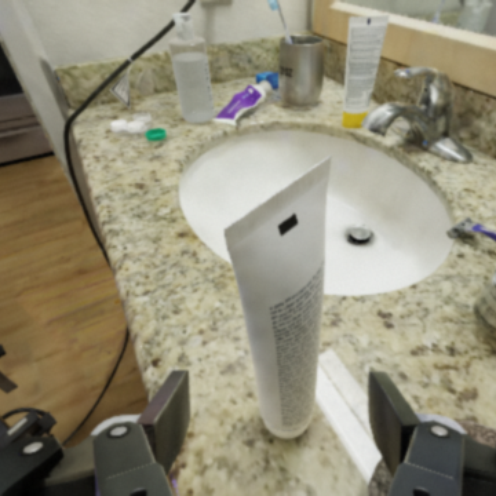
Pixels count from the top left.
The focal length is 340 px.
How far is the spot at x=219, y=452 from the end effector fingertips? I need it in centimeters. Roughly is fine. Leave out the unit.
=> 13
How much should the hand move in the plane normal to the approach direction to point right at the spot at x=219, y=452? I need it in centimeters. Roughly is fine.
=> left 4 and down 9
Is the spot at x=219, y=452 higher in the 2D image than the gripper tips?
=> no
